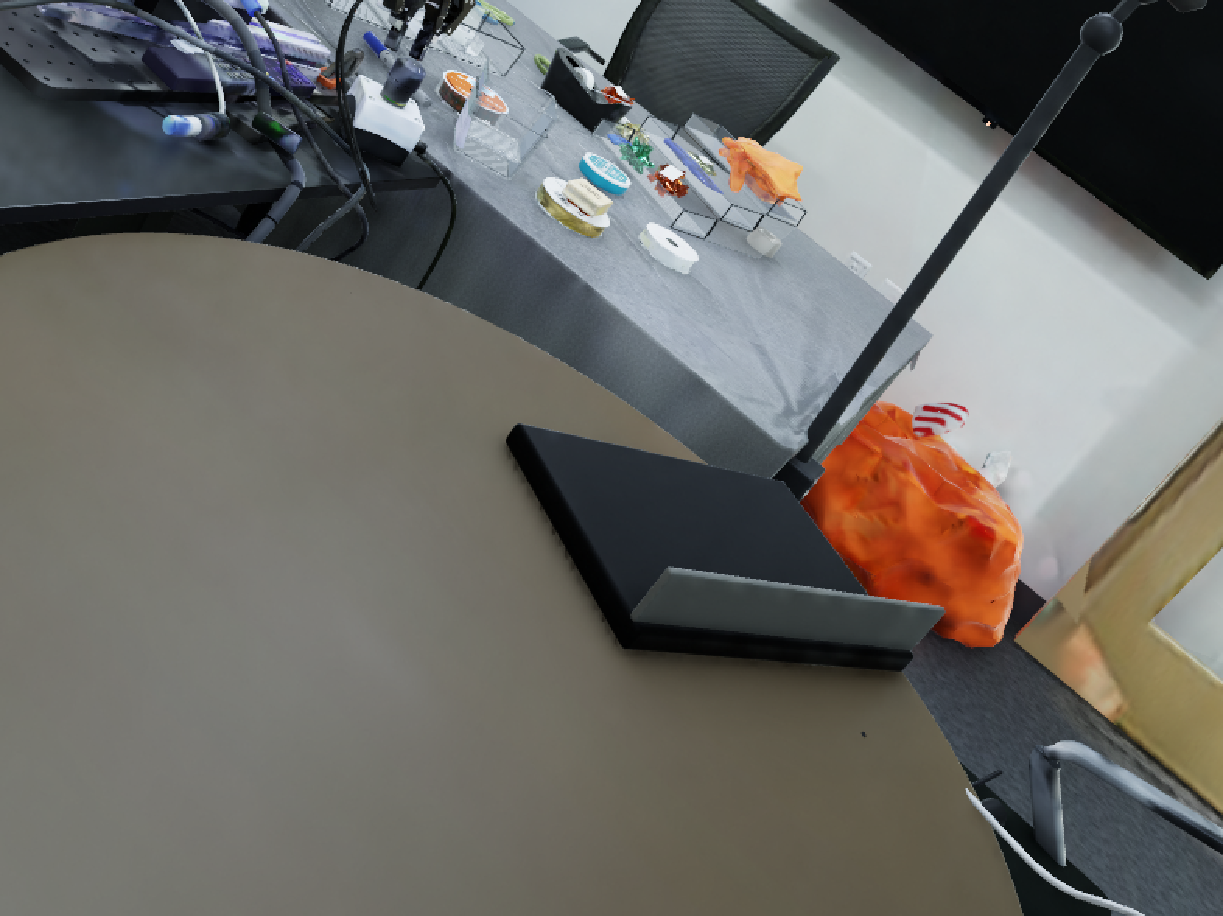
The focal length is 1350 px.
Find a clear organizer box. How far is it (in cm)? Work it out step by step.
Position in the image: (753, 240)
Opposite edges: (642, 123), (769, 250)
Size in the image = sqrt((769 - 642)^2 + (250 - 123)^2) = 180 px
True size ≈ 28.4 cm
Depth = focal length * true size / size in the image = 1350 * 28.4 / 180 = 213.0 cm
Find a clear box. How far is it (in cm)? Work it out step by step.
Position in the image: (480, 129)
Opposite edges: (462, 110), (524, 163)
Size in the image = sqrt((524 - 462)^2 + (163 - 110)^2) = 82 px
True size ≈ 10.5 cm
Depth = focal length * true size / size in the image = 1350 * 10.5 / 82 = 172.9 cm
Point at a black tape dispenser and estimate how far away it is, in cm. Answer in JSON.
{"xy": [581, 98], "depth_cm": 209.2}
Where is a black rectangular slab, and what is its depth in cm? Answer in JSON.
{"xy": [719, 560], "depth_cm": 116.3}
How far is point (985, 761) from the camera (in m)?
2.79
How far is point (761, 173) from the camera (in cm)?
200.7
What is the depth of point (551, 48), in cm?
240.7
